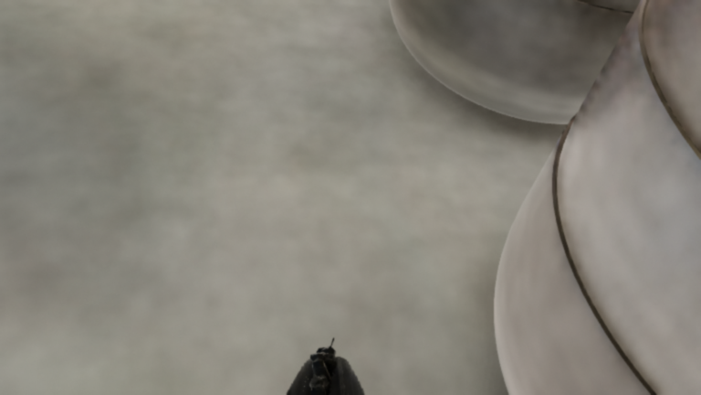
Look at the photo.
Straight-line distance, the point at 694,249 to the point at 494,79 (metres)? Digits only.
0.142

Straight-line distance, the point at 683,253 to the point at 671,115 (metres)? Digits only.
0.021

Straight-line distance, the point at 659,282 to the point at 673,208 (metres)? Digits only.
0.013

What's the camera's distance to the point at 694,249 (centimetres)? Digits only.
8.9

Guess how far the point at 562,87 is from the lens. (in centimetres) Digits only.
21.6

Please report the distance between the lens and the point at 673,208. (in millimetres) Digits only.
91

